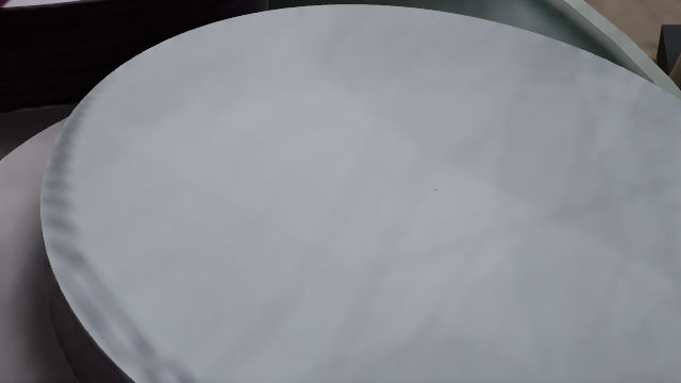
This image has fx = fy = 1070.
The surface at (453,213) lies at roughly 0.243 m from the camera.
The surface at (214,198) lies at roughly 0.237 m from the camera.
The surface at (98,321) lies at roughly 0.204 m from the camera.
The surface at (218,254) lies at roughly 0.223 m from the camera.
The surface at (671,338) lies at roughly 0.219 m from the camera.
The surface at (3,72) lies at roughly 0.287 m from the camera.
The distance from the camera to the surface at (156,310) is 0.208 m.
The direct distance between the surface at (214,198) and the surface at (453,213) works out to 0.054 m.
